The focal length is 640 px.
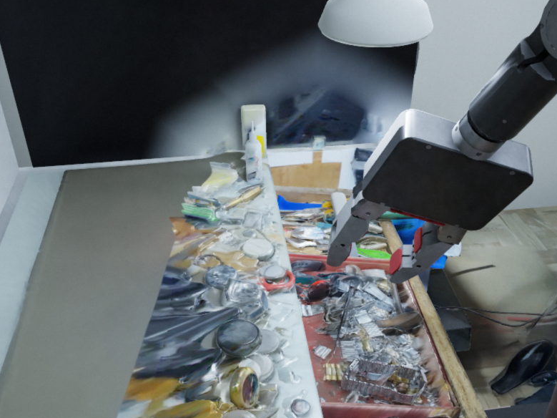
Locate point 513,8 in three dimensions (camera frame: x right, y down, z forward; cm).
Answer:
(79.6, -67.8, 216.9)

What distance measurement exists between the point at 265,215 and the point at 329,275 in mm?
133

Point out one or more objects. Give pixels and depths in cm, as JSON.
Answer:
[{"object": "silver watch band", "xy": [353, 371], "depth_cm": 76.3}, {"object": "red tray", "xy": [370, 416], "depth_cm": 73.5}]

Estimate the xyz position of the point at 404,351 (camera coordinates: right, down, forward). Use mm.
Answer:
(168, 190, 848)

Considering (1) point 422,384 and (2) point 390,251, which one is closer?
(1) point 422,384

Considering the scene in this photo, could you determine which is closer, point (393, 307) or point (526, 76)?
point (526, 76)

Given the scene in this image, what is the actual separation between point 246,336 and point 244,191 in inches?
14.50

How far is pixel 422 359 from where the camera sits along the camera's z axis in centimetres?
82.9

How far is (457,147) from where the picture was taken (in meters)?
0.611

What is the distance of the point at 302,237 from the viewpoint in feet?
3.368

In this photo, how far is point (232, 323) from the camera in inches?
28.03

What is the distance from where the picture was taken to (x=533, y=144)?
8.122ft

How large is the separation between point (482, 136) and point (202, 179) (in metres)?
0.546

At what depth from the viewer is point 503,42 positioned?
2.231 meters

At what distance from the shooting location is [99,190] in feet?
3.376

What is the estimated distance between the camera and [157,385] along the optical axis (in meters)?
0.669

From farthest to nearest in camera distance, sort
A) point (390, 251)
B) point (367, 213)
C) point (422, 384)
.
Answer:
point (390, 251) → point (422, 384) → point (367, 213)

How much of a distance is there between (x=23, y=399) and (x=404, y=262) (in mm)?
471
